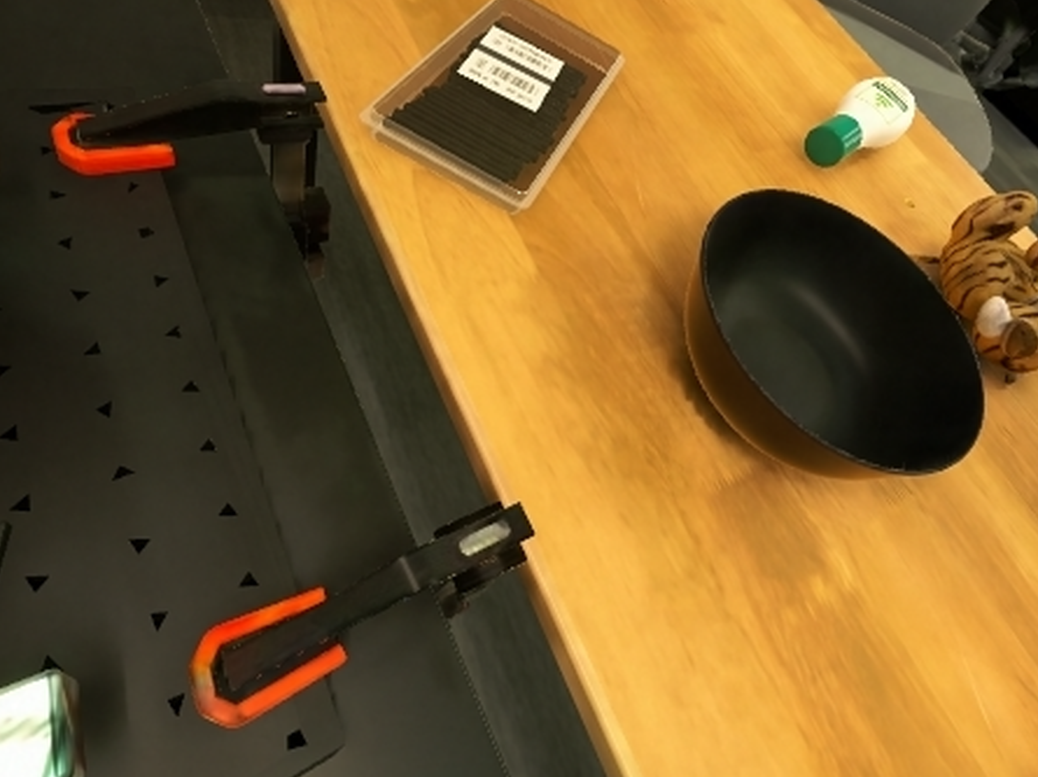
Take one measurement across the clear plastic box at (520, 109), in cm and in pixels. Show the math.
Physical size ~ 10.0 cm
Opposite edges: (430, 51), (571, 142)
Size in pixels = sqrt((571 - 430)**2 + (142 - 51)**2) = 168 px
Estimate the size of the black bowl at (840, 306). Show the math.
Physical size ~ 16.7 cm
Opposite edges: (706, 228), (946, 468)
Size in pixels = sqrt((946 - 706)**2 + (468 - 228)**2) = 339 px
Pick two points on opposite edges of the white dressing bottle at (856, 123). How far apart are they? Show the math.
Physical size ~ 5.5 cm
Opposite edges: (838, 105), (880, 146)
Size in pixels = sqrt((880 - 838)**2 + (146 - 105)**2) = 59 px
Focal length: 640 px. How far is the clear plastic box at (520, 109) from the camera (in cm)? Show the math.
Distance from the camera = focal length * physical size / size in pixels = 640 * 10.0 / 168 = 38.1 cm
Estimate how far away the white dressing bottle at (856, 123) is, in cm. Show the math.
Distance from the camera = focal length * physical size / size in pixels = 640 * 5.5 / 59 = 59.7 cm
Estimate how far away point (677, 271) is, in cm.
39.6
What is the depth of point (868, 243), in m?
0.390
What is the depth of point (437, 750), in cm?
21.7
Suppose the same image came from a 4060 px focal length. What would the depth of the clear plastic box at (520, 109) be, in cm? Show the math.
Distance from the camera = focal length * physical size / size in pixels = 4060 * 10.0 / 168 = 241.7 cm
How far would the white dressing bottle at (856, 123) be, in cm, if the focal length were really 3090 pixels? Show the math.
Distance from the camera = focal length * physical size / size in pixels = 3090 * 5.5 / 59 = 288.1 cm
